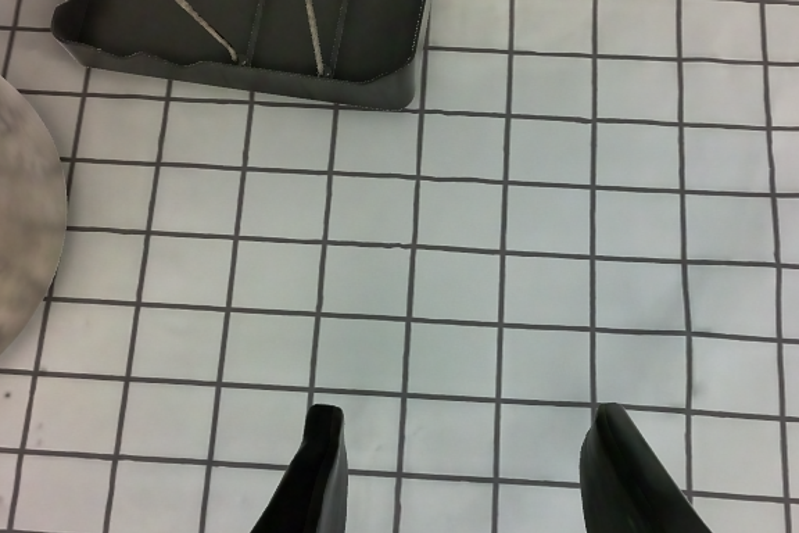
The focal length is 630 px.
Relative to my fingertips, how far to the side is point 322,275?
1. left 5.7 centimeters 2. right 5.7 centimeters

1

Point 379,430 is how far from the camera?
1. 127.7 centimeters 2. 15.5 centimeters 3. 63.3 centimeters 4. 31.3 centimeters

4

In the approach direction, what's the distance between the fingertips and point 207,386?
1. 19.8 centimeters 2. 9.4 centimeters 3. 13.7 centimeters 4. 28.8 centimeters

3

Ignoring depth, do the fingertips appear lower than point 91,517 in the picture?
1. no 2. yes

1

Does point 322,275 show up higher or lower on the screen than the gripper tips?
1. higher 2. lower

1

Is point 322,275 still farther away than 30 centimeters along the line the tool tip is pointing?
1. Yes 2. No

2

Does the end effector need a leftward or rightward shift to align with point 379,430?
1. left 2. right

1

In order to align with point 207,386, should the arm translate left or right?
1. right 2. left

2

